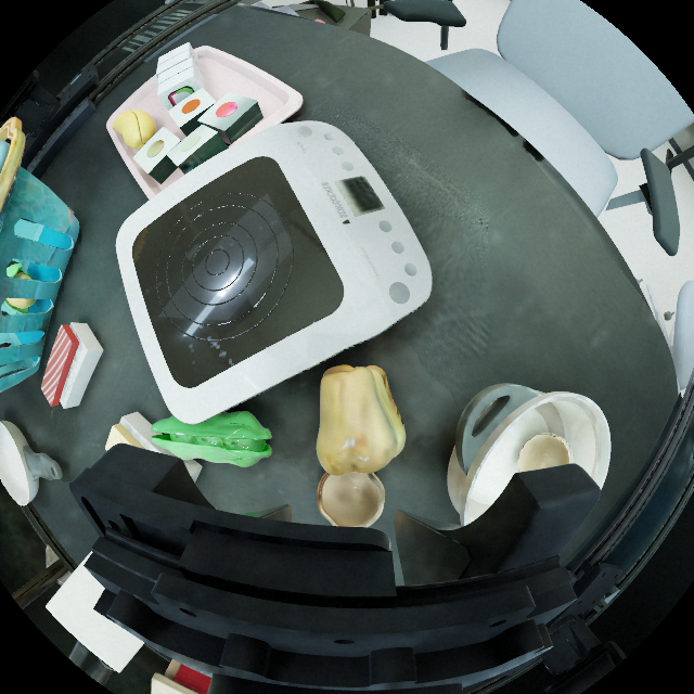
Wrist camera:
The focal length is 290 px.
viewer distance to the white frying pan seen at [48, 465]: 6.4 inches.
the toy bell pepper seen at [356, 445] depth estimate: 5.2 inches.
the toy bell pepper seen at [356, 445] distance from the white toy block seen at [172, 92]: 12.3 inches.
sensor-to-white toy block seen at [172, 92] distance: 5.8 inches.
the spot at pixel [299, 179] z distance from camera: 5.8 inches.
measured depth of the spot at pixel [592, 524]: 7.1 inches.
